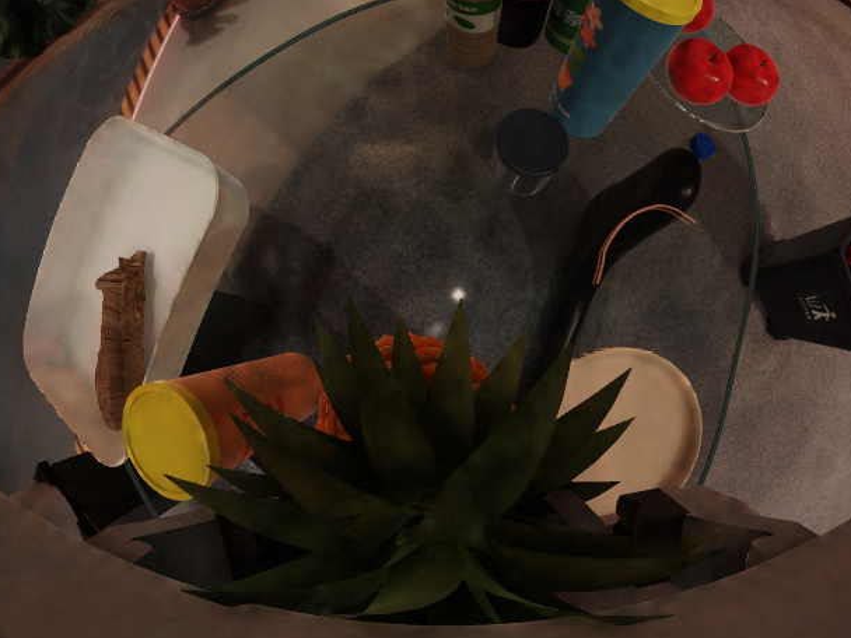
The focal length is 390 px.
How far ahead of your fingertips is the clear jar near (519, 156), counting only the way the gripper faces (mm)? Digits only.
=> 205
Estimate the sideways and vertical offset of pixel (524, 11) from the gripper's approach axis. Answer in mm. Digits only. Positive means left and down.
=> [-72, -336]
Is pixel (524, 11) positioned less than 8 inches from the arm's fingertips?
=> No
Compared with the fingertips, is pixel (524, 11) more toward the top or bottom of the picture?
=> Top
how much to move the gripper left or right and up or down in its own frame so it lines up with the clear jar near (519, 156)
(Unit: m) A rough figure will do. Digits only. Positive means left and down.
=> [-0.05, -0.17]
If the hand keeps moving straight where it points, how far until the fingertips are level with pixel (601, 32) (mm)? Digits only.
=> 124
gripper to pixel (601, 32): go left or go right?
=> right
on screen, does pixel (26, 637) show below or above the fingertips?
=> Below
